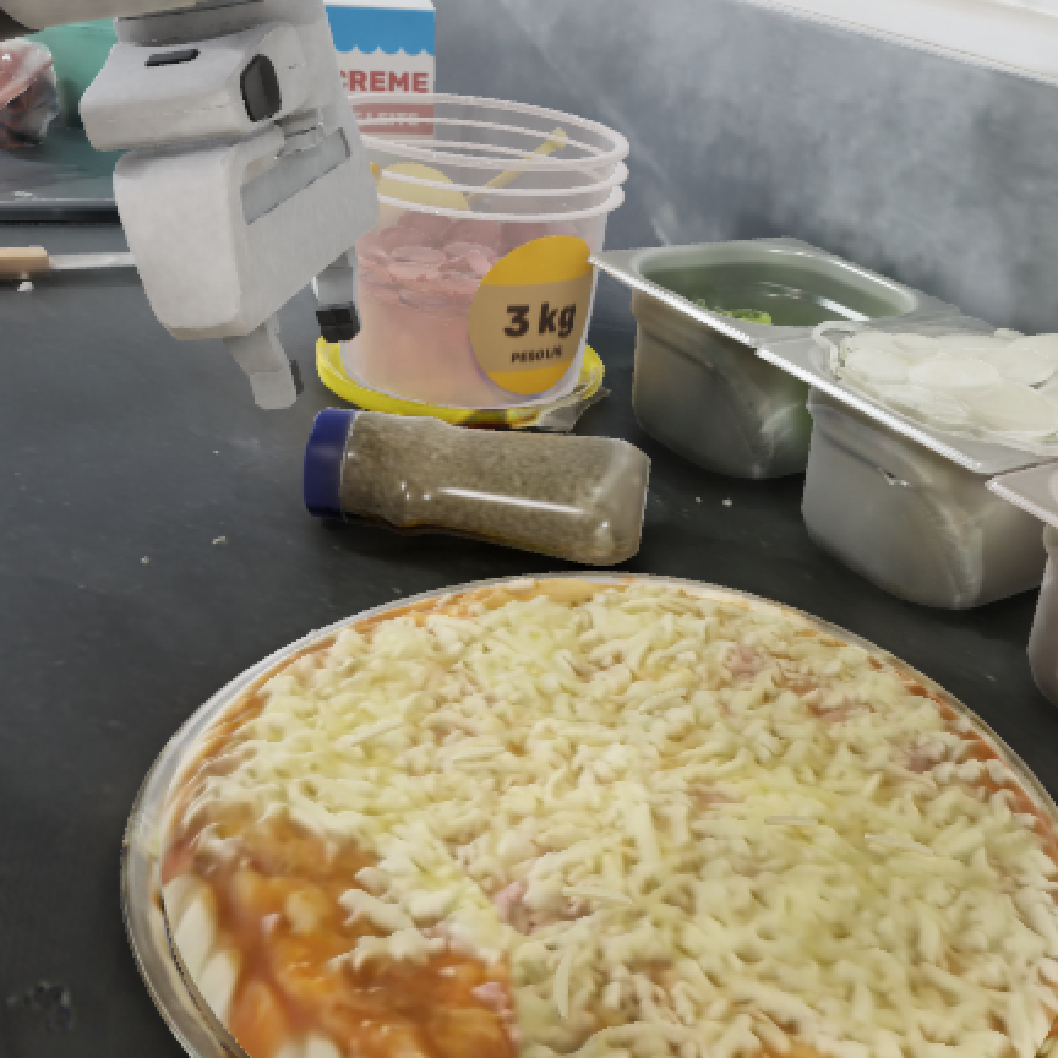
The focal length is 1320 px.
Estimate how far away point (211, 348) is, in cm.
87.2
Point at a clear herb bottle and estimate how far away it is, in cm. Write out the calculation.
Pixel: (483, 495)
Edge pixels: (342, 464), (643, 507)
Apparent span = sqrt((643 - 342)**2 + (507 - 464)**2) = 304 px
Real span ~ 15.0 cm
Distance = focal length * real span / apparent span = 1320 * 15.0 / 304 = 65.1 cm
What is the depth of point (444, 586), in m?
0.65
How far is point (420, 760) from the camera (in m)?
0.50
